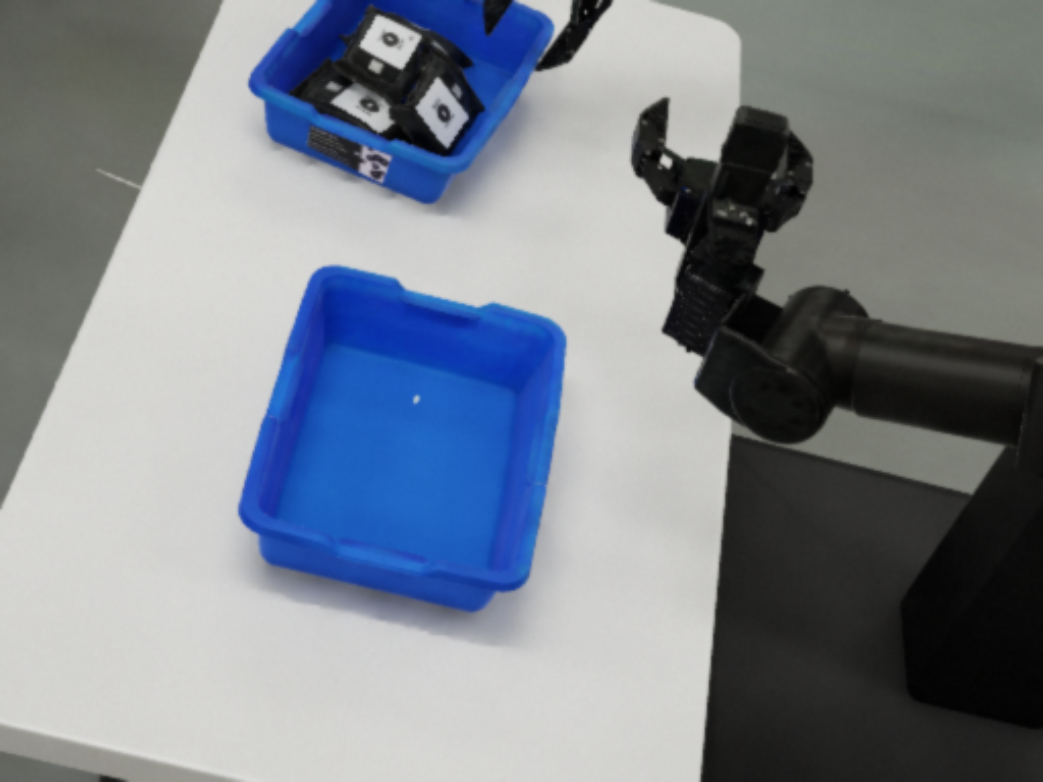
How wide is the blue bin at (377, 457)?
0.24 m or so.

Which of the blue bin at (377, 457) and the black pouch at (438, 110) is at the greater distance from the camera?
The black pouch is more distant.

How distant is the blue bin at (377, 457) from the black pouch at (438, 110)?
Close to 0.46 m.

